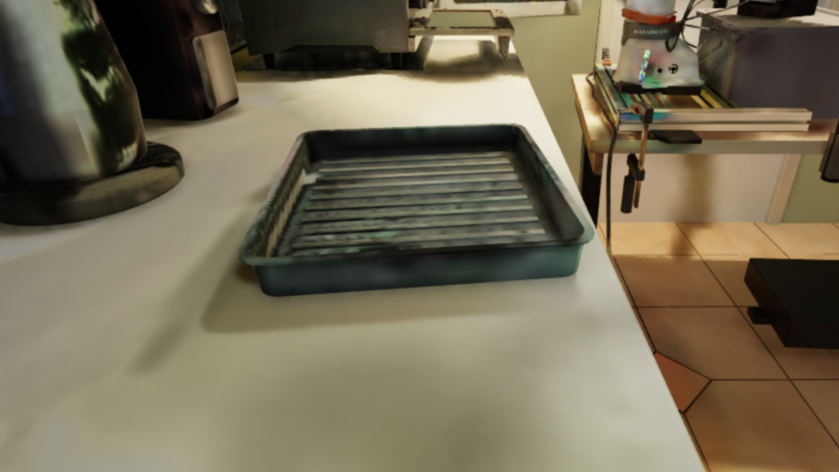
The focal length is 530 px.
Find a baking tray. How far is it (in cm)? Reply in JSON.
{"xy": [469, 192], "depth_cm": 50.5}
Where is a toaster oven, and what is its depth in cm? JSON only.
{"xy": [324, 18], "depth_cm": 95.3}
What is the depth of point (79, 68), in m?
0.440
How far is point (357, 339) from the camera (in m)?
0.324
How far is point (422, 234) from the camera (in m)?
0.435
